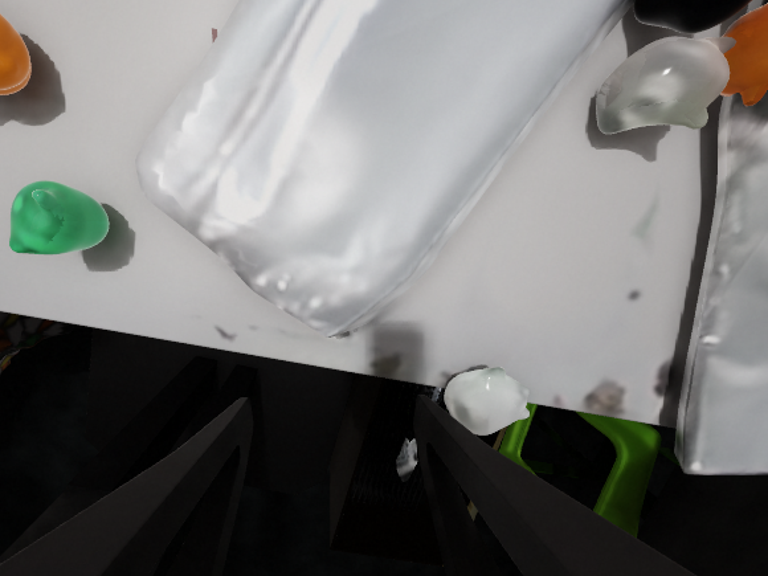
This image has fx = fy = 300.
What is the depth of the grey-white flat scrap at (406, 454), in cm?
58.6
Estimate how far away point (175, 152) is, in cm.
12.3
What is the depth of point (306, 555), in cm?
117.5
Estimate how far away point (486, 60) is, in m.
0.12
